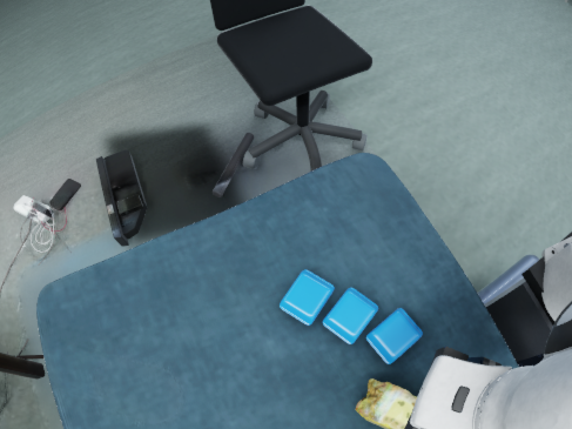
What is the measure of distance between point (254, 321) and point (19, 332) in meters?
1.308

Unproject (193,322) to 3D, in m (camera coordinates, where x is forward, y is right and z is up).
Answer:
(0.574, -0.145, -0.171)

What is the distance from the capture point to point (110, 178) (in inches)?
61.43

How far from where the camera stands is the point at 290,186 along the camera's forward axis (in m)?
0.690

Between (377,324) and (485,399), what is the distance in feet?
1.072

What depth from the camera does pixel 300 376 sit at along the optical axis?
0.533 m

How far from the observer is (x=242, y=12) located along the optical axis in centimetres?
131.6

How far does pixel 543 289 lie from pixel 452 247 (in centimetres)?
89.6

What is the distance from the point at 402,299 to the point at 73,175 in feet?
5.361

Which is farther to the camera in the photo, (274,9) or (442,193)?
(442,193)

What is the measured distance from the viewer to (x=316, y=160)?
4.910 ft

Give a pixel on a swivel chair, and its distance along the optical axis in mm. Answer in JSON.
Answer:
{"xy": [262, 48], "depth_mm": 1267}

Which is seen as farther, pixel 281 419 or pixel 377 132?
pixel 377 132

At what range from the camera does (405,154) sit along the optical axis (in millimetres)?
1638

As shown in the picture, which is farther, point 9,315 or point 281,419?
point 9,315

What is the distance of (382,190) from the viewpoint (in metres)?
0.681

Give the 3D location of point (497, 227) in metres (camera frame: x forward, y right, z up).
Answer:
(1.457, 0.898, -0.054)

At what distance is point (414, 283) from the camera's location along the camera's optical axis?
23.48 inches
